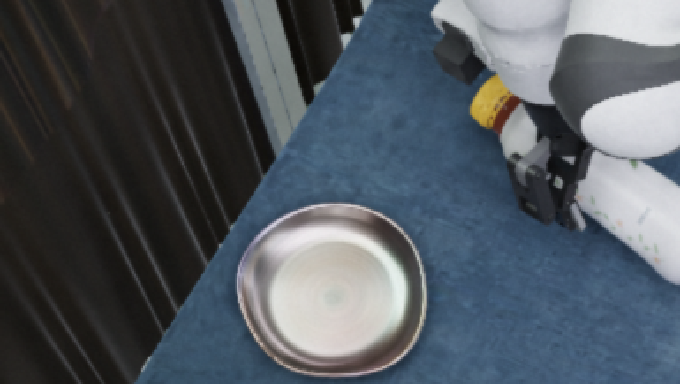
Edge to edge, the silver metal plate spans 14 cm.
